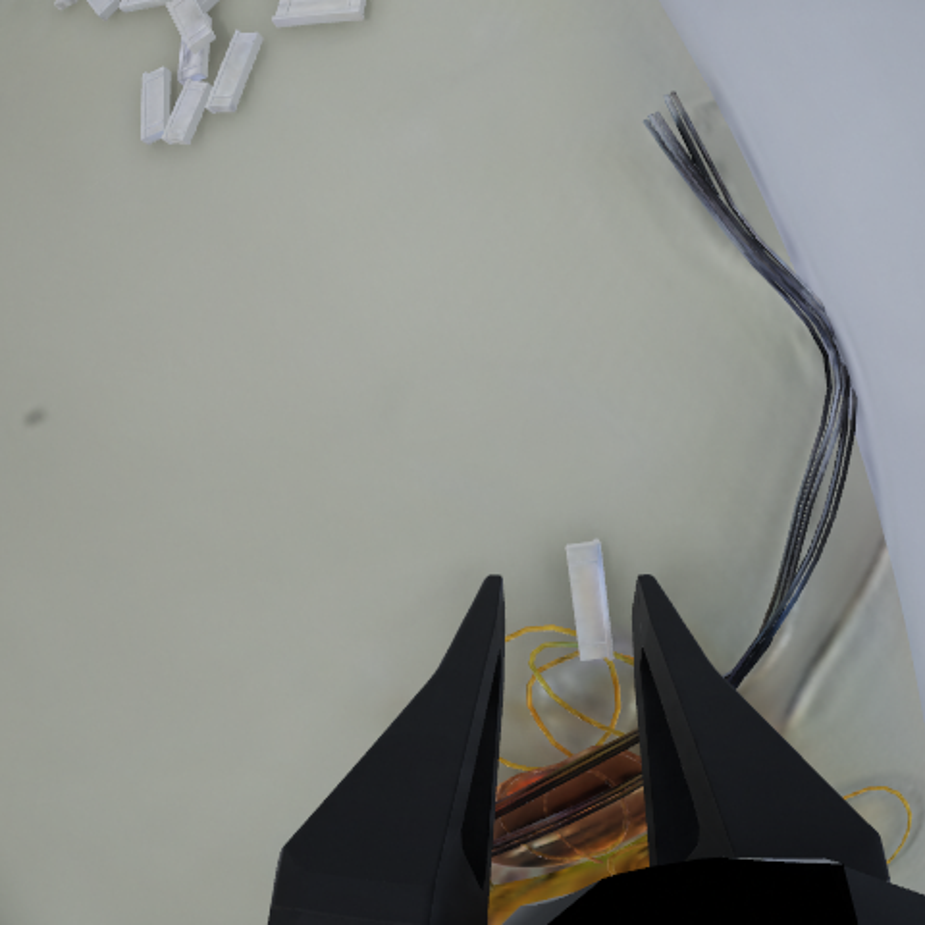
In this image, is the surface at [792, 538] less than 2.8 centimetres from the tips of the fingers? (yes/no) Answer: no
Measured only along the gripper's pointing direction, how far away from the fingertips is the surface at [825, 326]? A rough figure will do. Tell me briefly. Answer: Still 5 centimetres.
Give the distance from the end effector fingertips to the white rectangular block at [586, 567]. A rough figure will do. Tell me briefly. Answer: 2 centimetres, roughly.
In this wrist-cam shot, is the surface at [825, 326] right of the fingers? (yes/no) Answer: yes
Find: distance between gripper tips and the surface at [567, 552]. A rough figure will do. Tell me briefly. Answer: The surface at [567, 552] is 2 centimetres away.
